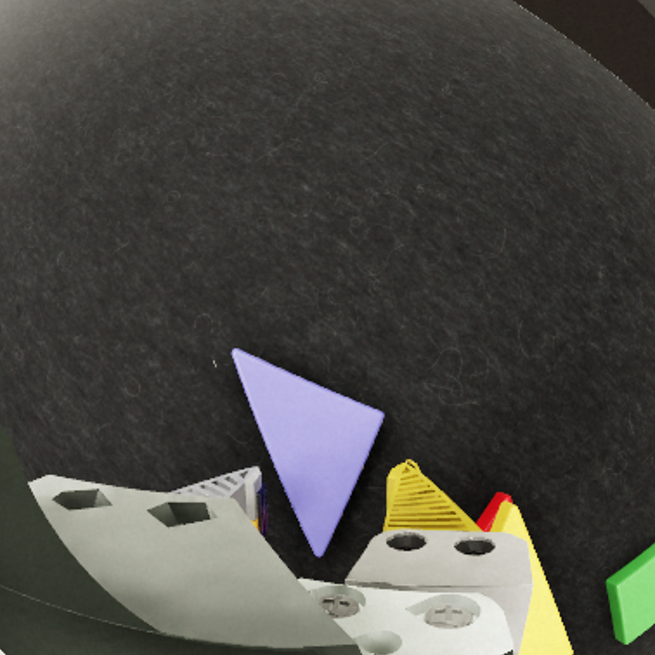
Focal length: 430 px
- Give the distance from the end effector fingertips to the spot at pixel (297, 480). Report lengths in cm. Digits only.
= 1.3
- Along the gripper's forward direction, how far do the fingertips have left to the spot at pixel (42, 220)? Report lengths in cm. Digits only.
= 1.9
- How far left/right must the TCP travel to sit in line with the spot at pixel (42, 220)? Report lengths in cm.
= left 11.2
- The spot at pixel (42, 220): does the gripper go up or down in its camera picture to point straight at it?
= up
